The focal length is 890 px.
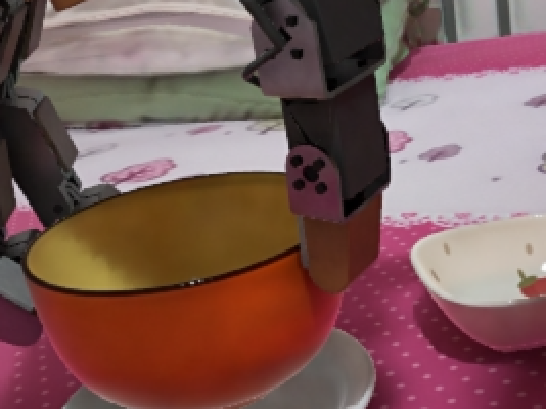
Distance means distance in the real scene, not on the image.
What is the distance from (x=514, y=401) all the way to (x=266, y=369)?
4.77 inches

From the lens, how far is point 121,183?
0.831m

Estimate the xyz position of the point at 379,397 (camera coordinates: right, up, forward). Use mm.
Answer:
(48, -87, 404)

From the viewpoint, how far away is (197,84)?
104.4 centimetres

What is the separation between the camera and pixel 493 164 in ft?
2.333

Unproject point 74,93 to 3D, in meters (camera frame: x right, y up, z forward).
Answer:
(-0.253, 0.142, 1.128)

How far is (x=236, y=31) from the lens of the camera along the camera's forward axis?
1.000 meters

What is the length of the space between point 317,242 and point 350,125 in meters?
0.045

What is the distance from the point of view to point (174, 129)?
1036 mm

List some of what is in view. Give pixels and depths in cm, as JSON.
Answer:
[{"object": "square dish", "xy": [493, 262], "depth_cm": 47.7}, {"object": "orange bowl", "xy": [117, 270], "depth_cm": 40.5}]

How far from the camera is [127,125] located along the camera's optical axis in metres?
1.133

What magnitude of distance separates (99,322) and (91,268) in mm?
91

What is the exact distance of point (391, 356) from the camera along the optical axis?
43.7cm

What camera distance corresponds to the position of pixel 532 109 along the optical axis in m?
0.843
